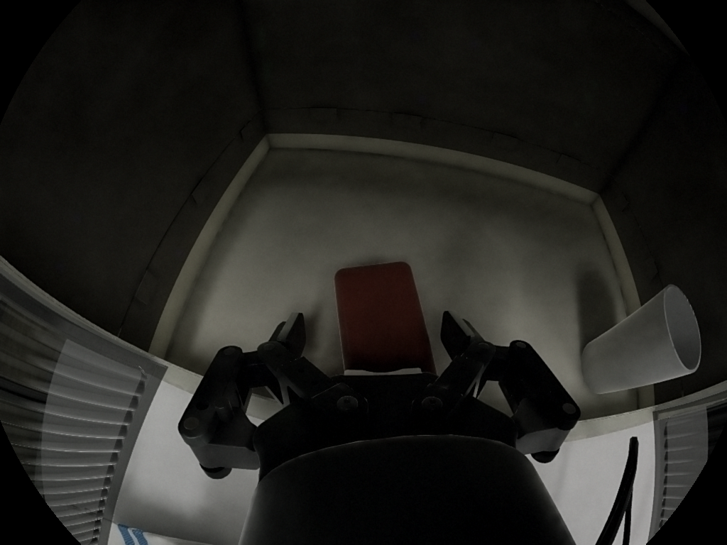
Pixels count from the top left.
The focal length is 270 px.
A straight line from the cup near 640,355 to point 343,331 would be 207 mm long.
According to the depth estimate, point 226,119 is 206 mm from the camera.
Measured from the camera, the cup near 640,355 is 107 mm away.
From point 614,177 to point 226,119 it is 452 mm.
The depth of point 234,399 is 93 mm.
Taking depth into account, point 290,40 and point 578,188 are 379 mm apart.
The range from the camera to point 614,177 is 224 mm.
